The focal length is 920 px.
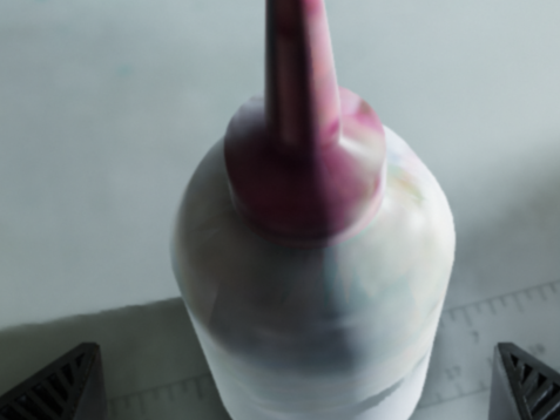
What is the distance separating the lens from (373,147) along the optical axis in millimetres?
130

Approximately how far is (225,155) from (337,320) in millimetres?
30

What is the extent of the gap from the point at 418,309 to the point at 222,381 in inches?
1.87

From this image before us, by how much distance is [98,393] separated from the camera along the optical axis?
0.167m

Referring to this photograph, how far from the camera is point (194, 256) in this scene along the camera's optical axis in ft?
0.473

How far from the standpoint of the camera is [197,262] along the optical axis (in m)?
0.144

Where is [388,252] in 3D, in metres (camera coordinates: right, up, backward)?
(0.016, -0.006, -0.139)

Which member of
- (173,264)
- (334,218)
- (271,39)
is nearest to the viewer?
(271,39)

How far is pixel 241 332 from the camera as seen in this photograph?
14.4 cm

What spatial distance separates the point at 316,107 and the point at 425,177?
3.7 centimetres

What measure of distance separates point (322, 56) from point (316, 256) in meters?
0.036

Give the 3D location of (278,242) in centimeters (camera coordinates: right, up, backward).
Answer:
(0.0, -0.5, -13.6)

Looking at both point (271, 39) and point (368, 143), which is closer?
point (271, 39)

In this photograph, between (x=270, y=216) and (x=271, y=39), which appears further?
(x=270, y=216)

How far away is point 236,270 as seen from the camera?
0.457 ft

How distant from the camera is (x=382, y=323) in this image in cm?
14.2

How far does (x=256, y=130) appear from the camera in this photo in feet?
0.429

